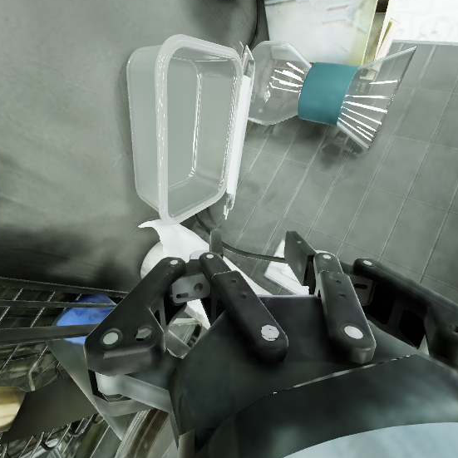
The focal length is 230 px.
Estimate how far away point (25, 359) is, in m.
0.235
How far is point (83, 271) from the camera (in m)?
0.269
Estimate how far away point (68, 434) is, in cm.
30.1
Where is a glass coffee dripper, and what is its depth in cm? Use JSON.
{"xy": [291, 76], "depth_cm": 34.3}
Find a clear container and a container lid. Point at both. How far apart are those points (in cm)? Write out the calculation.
Clear container: pixel (190, 75), depth ~ 27.7 cm
Container lid: pixel (246, 57), depth ~ 28.5 cm
Gap across the image ~ 7.3 cm
Depth gap = 28.5 - 27.7 = 0.8 cm
Total distance = sqrt(gap across the image**2 + depth gap**2) = sqrt(7.3**2 + 0.8**2) = 7.3 cm
